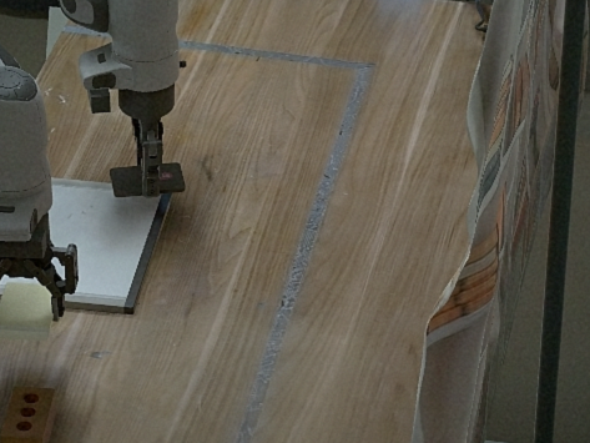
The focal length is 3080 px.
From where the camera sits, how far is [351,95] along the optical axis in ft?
14.541

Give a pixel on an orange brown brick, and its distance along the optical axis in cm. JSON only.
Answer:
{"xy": [40, 403], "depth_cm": 376.6}

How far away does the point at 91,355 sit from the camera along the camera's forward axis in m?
3.912

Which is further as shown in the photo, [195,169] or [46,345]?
[195,169]

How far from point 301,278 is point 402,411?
308 mm

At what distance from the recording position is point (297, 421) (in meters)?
3.805

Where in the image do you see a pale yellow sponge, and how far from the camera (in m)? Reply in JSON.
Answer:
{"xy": [23, 313], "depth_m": 3.805}

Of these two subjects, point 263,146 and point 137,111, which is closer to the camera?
point 137,111

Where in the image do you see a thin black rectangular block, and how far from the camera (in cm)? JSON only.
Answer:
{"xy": [130, 187], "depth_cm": 413.7}

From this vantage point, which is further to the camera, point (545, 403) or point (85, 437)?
point (85, 437)

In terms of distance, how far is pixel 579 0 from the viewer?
3174 mm

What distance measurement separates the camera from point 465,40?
4.562 m

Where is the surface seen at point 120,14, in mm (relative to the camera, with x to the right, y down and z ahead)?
(-226, -268, 3977)

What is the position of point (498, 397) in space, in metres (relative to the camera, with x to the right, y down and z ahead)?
(0.348, 0.301, 5.270)

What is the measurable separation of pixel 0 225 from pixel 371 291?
595 mm

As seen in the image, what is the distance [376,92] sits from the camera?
174.74 inches

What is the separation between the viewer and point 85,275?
13.241 feet

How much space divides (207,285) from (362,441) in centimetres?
38.0

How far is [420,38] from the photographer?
456.7 cm

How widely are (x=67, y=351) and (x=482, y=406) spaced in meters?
0.536
